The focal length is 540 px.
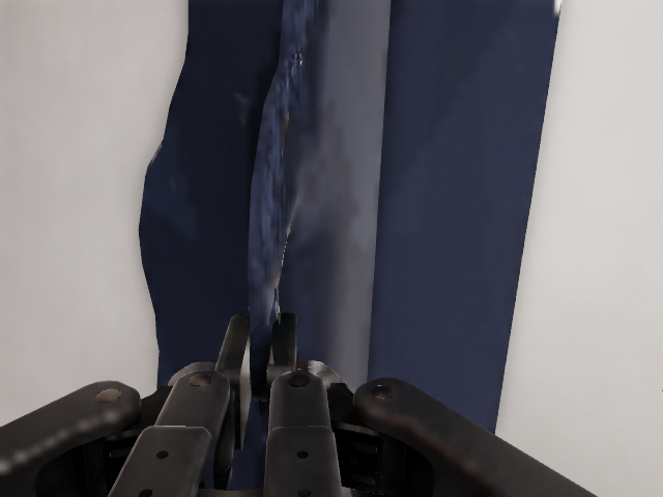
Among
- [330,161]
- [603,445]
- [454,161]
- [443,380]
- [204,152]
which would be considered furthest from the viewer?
[603,445]

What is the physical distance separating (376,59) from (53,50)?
0.573 ft

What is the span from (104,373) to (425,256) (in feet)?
0.695

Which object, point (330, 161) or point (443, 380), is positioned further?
point (443, 380)

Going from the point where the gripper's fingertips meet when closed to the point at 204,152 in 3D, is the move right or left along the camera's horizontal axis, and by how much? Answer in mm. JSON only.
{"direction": "left", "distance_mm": 48}

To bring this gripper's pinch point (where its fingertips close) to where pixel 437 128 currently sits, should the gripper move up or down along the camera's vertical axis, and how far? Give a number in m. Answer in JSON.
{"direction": "up", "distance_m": 0.087}

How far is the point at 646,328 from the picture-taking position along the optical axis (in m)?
0.344

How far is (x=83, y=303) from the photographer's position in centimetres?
32.0

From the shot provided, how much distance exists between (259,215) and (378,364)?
162 millimetres

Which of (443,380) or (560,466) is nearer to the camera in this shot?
(443,380)

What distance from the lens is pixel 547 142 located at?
0.304 meters

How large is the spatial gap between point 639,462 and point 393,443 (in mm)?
350

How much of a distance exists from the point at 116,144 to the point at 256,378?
0.195m

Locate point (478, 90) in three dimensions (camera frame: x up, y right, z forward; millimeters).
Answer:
(78, 72, 263)

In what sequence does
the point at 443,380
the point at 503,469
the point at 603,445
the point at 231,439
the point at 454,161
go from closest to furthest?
the point at 503,469
the point at 231,439
the point at 454,161
the point at 443,380
the point at 603,445

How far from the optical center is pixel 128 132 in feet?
0.956

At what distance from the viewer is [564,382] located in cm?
35.3

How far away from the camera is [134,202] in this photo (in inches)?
11.93

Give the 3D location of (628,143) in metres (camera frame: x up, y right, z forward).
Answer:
(0.060, 0.170, 0.307)

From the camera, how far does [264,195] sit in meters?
0.143

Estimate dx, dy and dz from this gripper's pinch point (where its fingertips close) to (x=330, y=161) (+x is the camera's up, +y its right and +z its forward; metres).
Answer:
(0.059, 0.021, 0.013)

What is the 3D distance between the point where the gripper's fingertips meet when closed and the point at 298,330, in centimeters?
2.2

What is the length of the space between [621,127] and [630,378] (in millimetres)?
166

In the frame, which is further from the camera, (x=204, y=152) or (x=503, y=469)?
(x=204, y=152)

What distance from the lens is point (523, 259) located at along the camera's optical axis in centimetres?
32.5

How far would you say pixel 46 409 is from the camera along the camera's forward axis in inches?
4.22

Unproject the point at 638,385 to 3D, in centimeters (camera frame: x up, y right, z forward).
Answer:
(-9.1, 20.4, 35.6)
